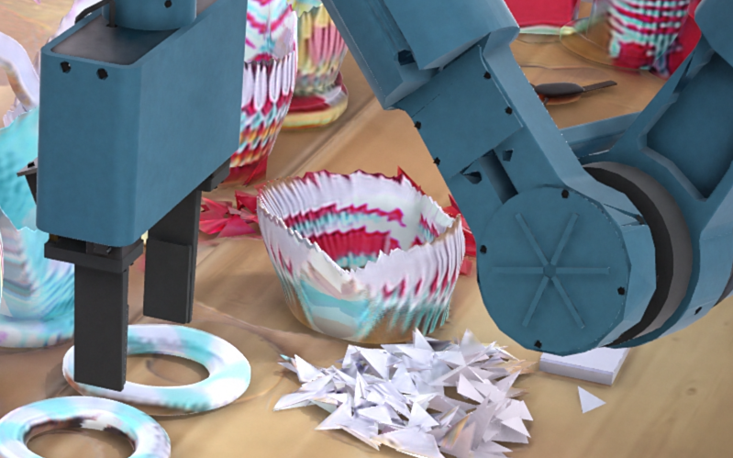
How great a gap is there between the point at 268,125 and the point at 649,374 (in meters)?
0.331

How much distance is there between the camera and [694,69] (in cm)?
120.1

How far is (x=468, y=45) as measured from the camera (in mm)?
1185

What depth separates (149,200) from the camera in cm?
124.5

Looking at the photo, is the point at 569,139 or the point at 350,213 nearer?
the point at 569,139

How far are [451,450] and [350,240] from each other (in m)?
0.235

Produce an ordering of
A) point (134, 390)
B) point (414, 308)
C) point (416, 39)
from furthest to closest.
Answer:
1. point (414, 308)
2. point (134, 390)
3. point (416, 39)

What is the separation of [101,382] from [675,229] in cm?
27.7

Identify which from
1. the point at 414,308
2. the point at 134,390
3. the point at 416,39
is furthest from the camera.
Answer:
the point at 414,308

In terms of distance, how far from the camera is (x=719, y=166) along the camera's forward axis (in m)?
1.209

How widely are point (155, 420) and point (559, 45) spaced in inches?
28.39

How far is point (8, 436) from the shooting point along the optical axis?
1.429 m

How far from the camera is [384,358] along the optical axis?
1.552 meters

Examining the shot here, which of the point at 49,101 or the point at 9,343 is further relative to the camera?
the point at 9,343

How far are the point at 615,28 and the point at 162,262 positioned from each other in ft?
2.586

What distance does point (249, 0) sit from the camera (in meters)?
1.842

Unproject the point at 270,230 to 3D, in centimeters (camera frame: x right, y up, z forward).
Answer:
(-5.4, -0.1, 160.2)

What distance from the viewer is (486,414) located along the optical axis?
1.478 m

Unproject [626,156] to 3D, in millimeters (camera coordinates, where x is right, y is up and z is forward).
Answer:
(112, 31, 1220)

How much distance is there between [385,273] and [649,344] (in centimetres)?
16.7

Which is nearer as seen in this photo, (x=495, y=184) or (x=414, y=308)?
(x=495, y=184)

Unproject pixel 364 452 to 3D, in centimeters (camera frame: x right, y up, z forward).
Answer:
(-0.1, -11.6, 147.4)

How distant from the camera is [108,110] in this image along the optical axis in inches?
47.59
